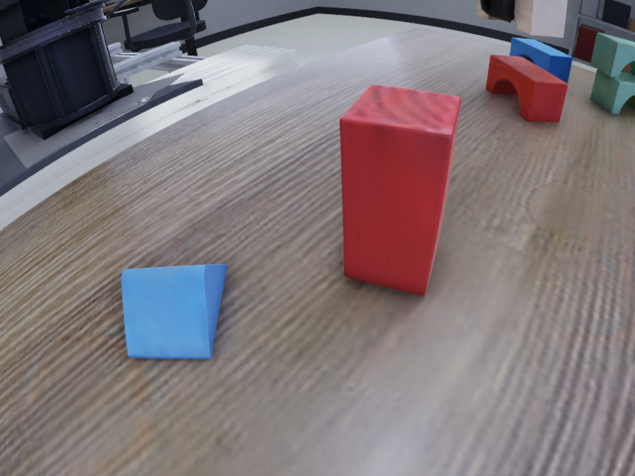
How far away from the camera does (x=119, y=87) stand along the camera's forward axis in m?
0.277

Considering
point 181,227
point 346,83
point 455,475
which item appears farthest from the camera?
point 346,83

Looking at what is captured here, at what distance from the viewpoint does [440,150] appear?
0.088 m

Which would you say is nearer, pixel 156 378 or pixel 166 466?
pixel 166 466

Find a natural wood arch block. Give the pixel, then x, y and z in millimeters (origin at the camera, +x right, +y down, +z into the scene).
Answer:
(530,12), at (125, -135, 178)

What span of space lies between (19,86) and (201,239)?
8.89 inches

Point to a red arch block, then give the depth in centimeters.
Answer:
(515, 79), 22.4 centimeters

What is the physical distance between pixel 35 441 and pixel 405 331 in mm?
124

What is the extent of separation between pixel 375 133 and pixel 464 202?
0.086 metres

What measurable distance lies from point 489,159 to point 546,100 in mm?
80

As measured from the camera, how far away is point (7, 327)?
4.79 inches

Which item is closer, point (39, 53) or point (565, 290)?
point (565, 290)

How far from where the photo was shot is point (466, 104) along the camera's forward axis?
0.805 ft

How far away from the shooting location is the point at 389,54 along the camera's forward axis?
34.5 cm

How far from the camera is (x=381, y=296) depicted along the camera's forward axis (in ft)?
0.413

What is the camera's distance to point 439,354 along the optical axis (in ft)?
0.352

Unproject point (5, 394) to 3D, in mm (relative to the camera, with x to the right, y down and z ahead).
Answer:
(-112, 55, 99)

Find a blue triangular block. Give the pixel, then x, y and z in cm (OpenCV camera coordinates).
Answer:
(157, 295), at (-4.9, 1.8, 11.2)

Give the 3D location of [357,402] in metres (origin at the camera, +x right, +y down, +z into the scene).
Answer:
(0.011, 0.045, 0.098)

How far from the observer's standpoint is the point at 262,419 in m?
0.096
